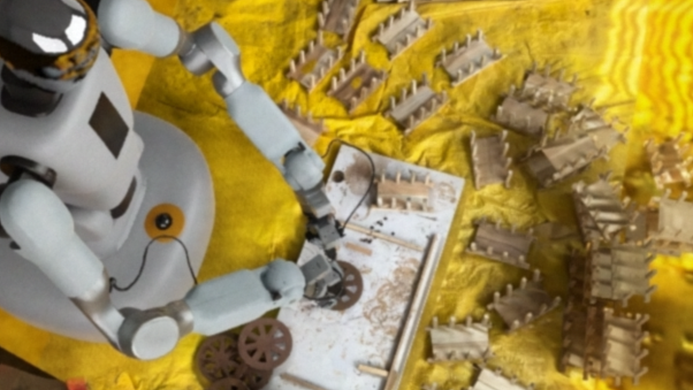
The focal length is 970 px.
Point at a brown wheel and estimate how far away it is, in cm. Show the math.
Pixel: (223, 352)
Opposite edges: (198, 365), (239, 352)
Apparent size = √((239 − 198)² + (365 − 352)²) = 43 px
Real size ≈ 10.6 cm
Depth = focal length × real size ÷ apparent size = 970 × 10.6 ÷ 43 = 239.1 cm
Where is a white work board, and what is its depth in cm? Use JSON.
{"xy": [322, 361], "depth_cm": 233.3}
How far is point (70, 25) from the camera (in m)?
1.467
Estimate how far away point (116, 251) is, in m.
2.211
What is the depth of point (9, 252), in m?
2.225
